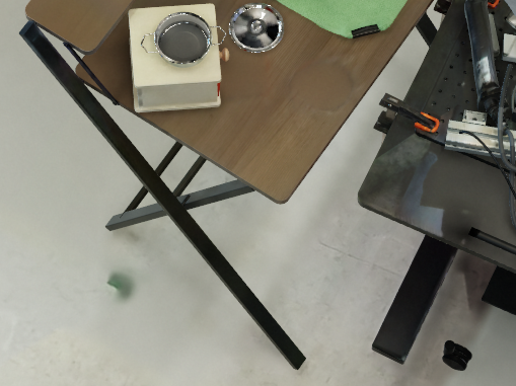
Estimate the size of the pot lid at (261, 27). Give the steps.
Real span ~ 9.8 cm
Edge pixels: (229, 27), (284, 27)
Span in pixels = 284 - 229 = 55 px
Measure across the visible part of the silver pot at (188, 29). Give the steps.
Real span ~ 9.8 cm
Edge pixels: (170, 64), (195, 14)
Span in pixels = sqrt((195 - 170)**2 + (64 - 14)**2) = 56 px
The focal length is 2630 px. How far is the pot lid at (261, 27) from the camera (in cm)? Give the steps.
Depth = focal length * real span / span in pixels = 2630 * 9.8 / 55 = 468.6 cm
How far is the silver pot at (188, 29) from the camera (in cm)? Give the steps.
Depth = focal length * real span / span in pixels = 2630 * 9.8 / 56 = 460.3 cm
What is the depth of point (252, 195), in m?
5.293
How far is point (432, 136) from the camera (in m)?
4.512
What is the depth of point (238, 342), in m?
5.183
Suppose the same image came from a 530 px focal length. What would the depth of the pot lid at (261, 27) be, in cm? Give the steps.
Depth = focal length * real span / span in pixels = 530 * 9.8 / 55 = 94.4 cm
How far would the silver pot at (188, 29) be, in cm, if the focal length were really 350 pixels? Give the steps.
Depth = focal length * real span / span in pixels = 350 * 9.8 / 56 = 61.3 cm
